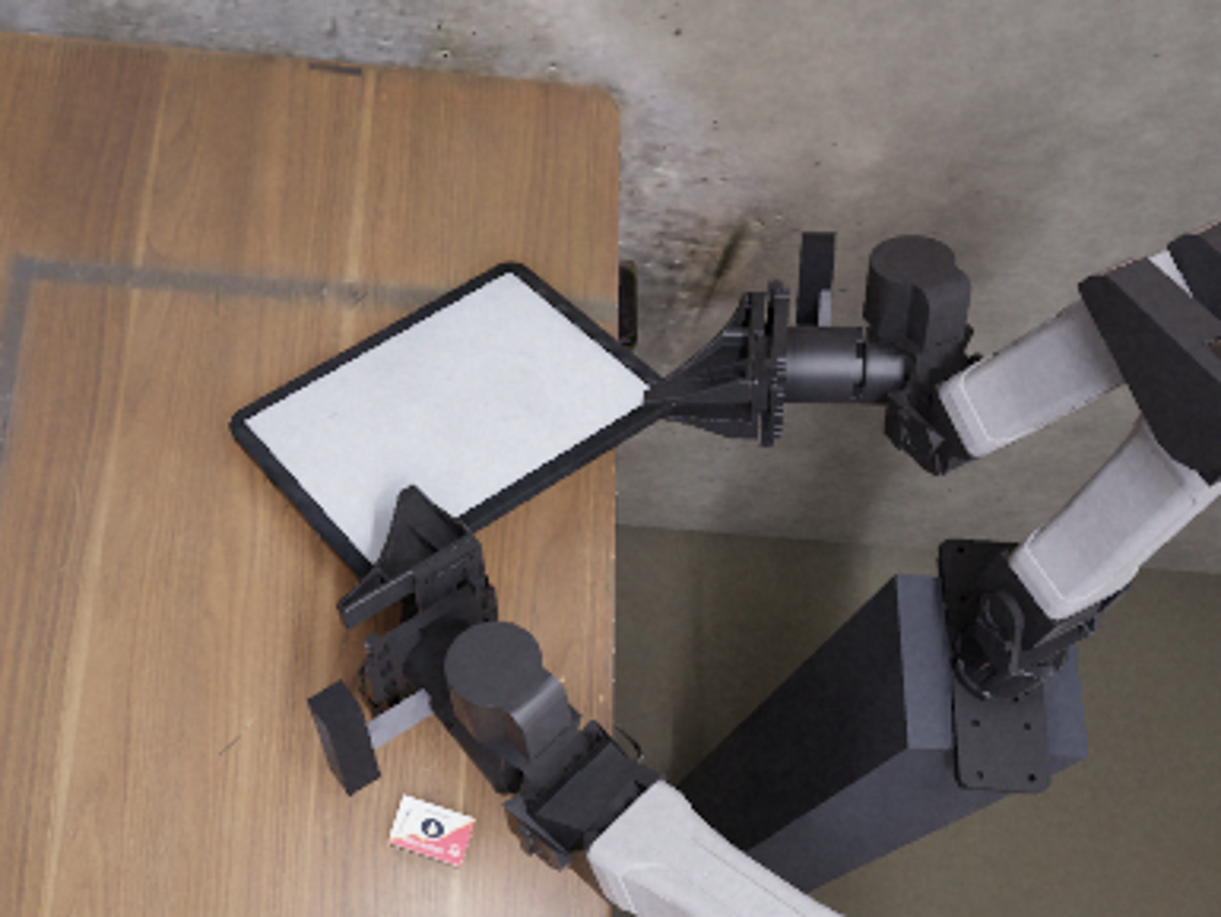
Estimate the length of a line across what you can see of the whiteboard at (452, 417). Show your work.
Real size ≈ 28.0 cm
Endpoints: (292, 507), (605, 332)
Size in the image = √((605 - 292)² + (507 - 332)²) = 359 px
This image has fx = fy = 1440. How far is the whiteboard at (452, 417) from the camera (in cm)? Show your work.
Distance = focal length · real size / size in the image = 1440 · 28.0 / 359 = 112.3 cm
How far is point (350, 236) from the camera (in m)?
1.18
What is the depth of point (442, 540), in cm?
93.9
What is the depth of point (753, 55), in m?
1.21
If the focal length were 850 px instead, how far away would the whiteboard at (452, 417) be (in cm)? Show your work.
Distance = focal length · real size / size in the image = 850 · 28.0 / 359 = 66.3 cm
